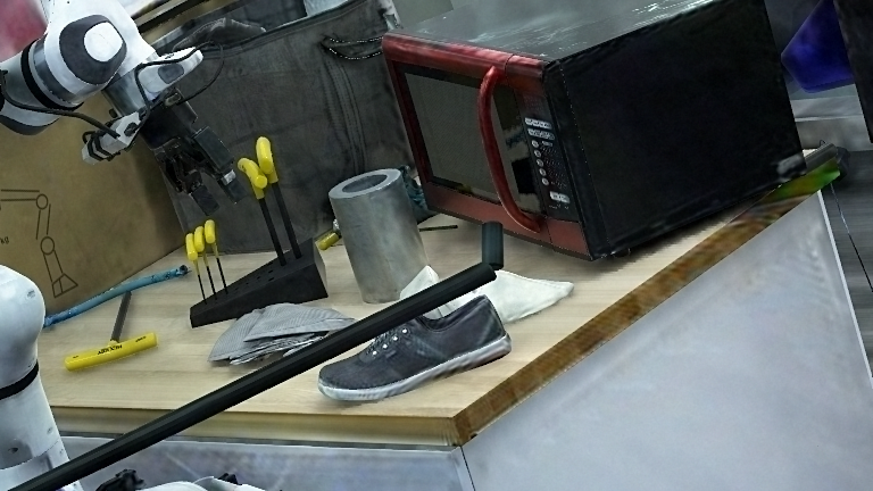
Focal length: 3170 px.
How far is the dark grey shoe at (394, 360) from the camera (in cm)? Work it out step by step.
Real size: about 23.7 cm
Opposite edges: (318, 388), (502, 322)
Apparent size = sqrt((502 - 318)^2 + (388 - 322)^2) = 195 px
Depth = focal length * real size / apparent size = 3170 * 23.7 / 195 = 385.3 cm
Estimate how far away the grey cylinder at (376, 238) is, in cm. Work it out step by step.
Real size: about 9.9 cm
Opposite edges: (345, 248), (417, 225)
Apparent size = sqrt((417 - 345)^2 + (248 - 225)^2) = 76 px
Depth = focal length * real size / apparent size = 3170 * 9.9 / 76 = 412.9 cm
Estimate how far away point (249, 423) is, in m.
3.953
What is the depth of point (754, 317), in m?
4.163
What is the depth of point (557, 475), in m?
3.876
